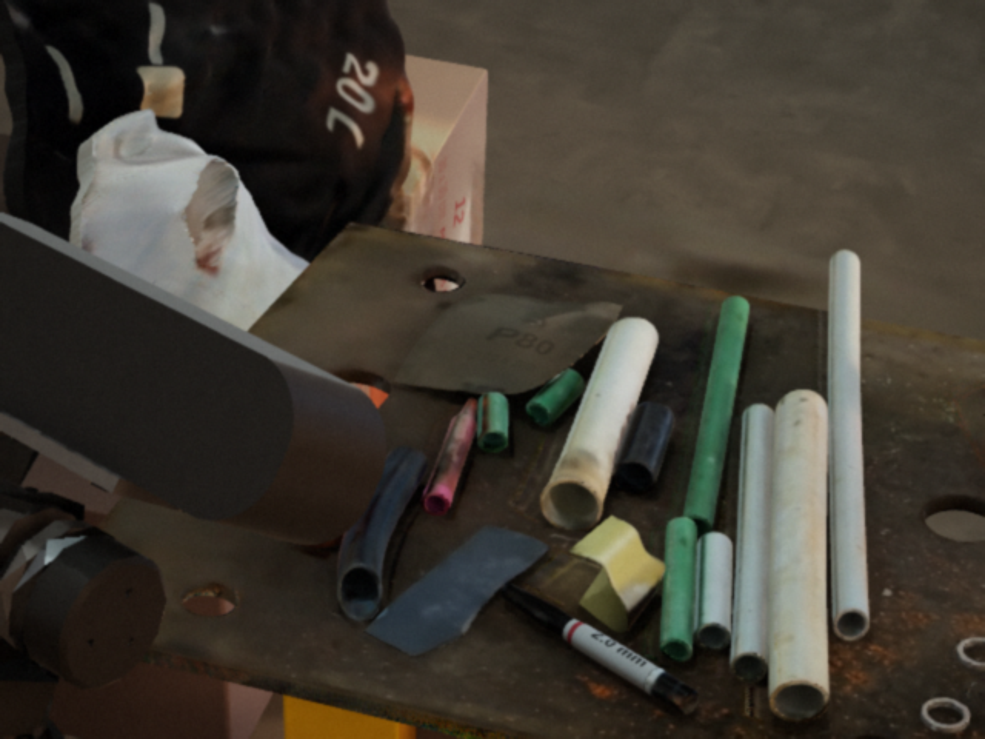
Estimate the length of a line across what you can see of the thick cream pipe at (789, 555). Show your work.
Actual size ≈ 3.3 cm
Opposite edges: (769, 555), (826, 555)
Size in the image = 826 − 769 = 57 px
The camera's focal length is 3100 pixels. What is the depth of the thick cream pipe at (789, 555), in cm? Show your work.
Distance = focal length × actual size ÷ size in the image = 3100 × 3.3 ÷ 57 = 179.5 cm
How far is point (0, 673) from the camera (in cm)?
79.5
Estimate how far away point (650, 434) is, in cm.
192.1
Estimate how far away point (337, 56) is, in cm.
304.5
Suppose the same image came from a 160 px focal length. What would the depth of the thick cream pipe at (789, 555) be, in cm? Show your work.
Distance = focal length × actual size ÷ size in the image = 160 × 3.3 ÷ 57 = 9.3 cm
